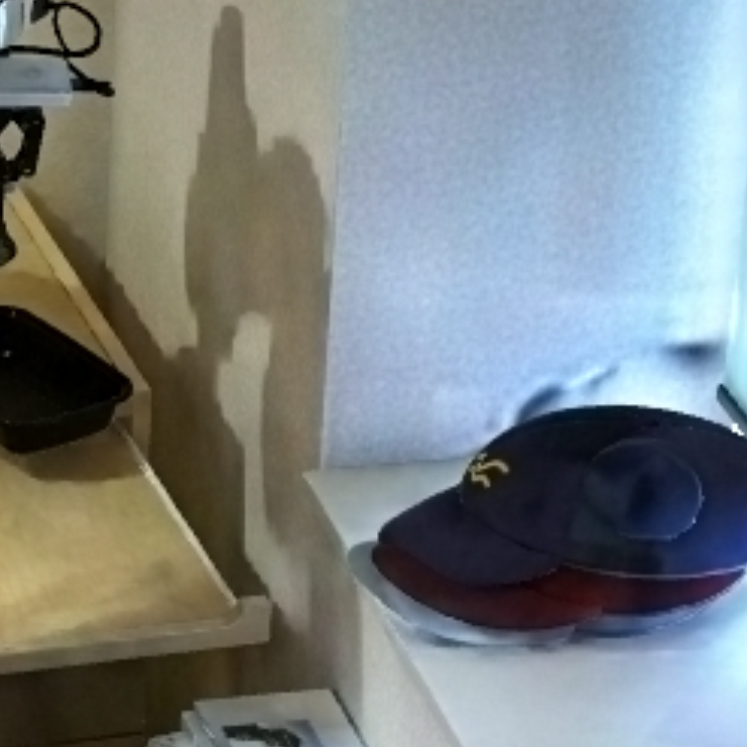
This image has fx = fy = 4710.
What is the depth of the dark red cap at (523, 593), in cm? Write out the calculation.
Physical size ~ 24.8 cm
Edges: (393, 584), (698, 605)
Size in the image = sqrt((698 - 393)**2 + (605 - 584)**2) = 306 px
Distance = focal length * physical size / size in the image = 4710 * 24.8 / 306 = 381.7 cm
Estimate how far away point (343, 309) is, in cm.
401.1
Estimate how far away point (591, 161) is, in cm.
398.9
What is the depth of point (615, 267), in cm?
404.4
